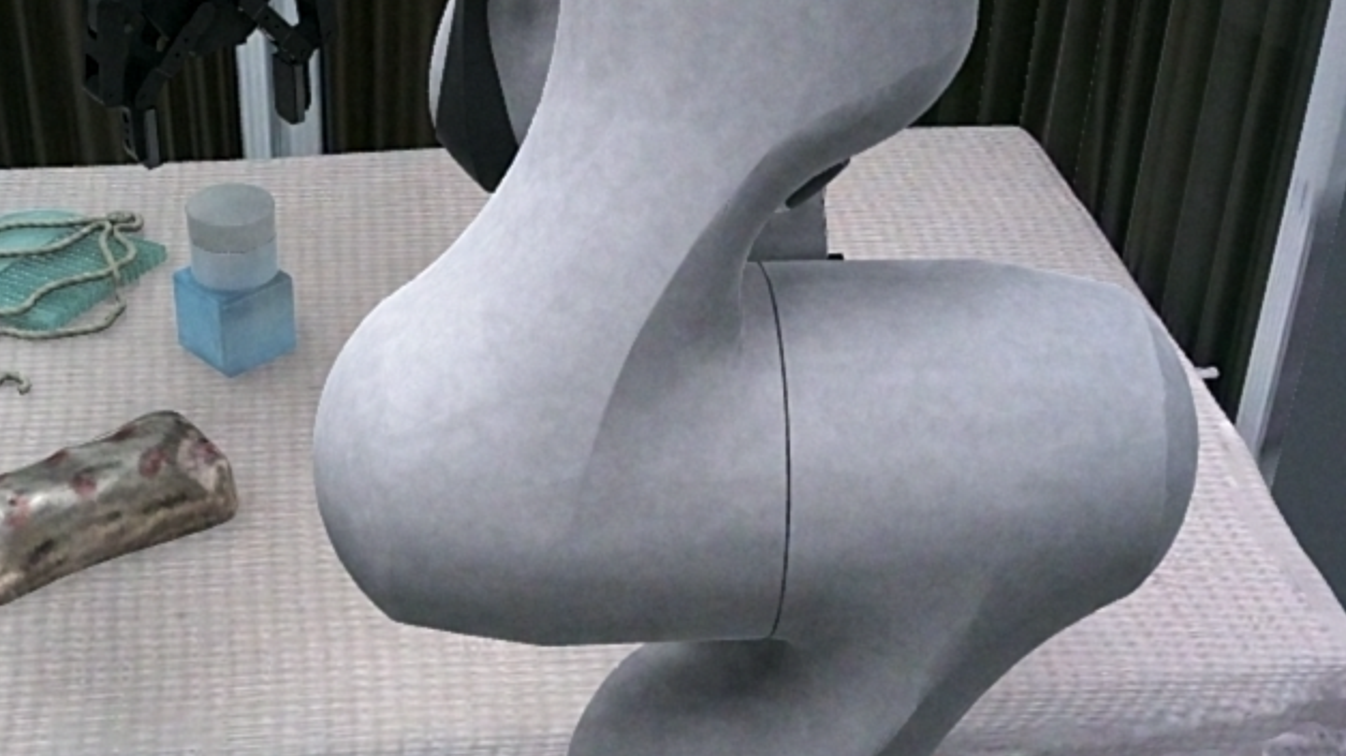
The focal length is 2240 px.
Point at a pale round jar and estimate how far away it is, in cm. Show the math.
Position in the image: (258, 265)
Opposite edges: (191, 266), (278, 259)
Apparent span = √((278 - 191)² + (266 - 259)²) = 87 px
Actual span ≈ 5.0 cm
Distance = focal length × actual span / apparent span = 2240 × 5.0 / 87 = 128.7 cm
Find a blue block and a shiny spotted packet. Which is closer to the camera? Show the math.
Blue block: pixel (209, 314), depth ≈ 128.8 cm
Shiny spotted packet: pixel (153, 482), depth ≈ 116.9 cm
Depths: 116.9 < 128.8
Closer: shiny spotted packet
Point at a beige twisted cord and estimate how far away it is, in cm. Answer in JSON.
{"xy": [106, 224], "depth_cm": 139.3}
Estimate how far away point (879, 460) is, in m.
0.604
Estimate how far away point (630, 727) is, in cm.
70.3
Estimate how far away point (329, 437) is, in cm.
61.8
